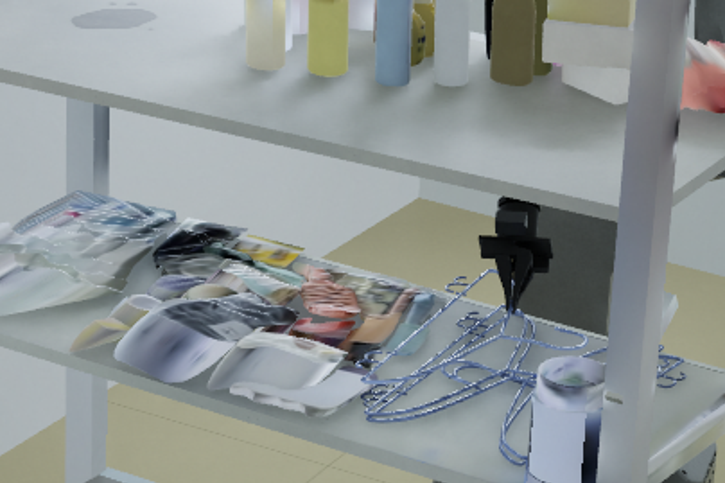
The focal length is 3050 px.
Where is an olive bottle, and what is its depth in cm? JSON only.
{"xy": [508, 63], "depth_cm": 409.5}
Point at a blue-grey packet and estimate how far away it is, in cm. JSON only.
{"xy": [103, 212], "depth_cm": 457.4}
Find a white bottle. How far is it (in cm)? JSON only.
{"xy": [451, 52], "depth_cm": 408.0}
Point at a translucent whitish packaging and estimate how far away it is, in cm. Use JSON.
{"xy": [60, 266], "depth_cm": 439.8}
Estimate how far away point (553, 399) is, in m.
3.831
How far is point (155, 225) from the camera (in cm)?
459.2
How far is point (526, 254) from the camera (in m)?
4.282
